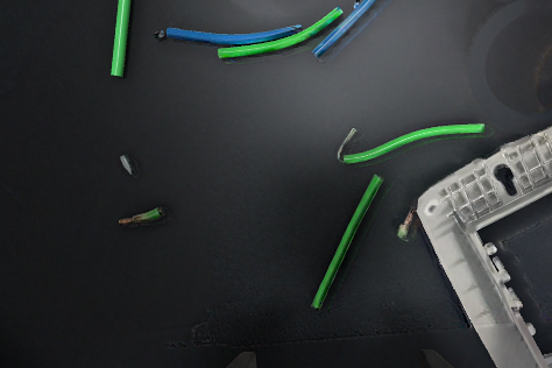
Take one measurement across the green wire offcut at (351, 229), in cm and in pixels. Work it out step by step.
True size ≈ 5.5 cm
Edges: (313, 309), (378, 176)
Size in the image = √((378 - 313)² + (309 - 176)²) = 148 px
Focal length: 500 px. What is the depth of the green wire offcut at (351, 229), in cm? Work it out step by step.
Distance from the camera = focal length × true size / size in the image = 500 × 5.5 / 148 = 18.6 cm
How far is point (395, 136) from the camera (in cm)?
18.2
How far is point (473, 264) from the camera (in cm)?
18.6
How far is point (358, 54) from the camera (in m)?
0.177
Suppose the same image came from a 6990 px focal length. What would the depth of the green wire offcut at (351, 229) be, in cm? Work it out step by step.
Distance from the camera = focal length × true size / size in the image = 6990 × 5.5 / 148 = 259.8 cm
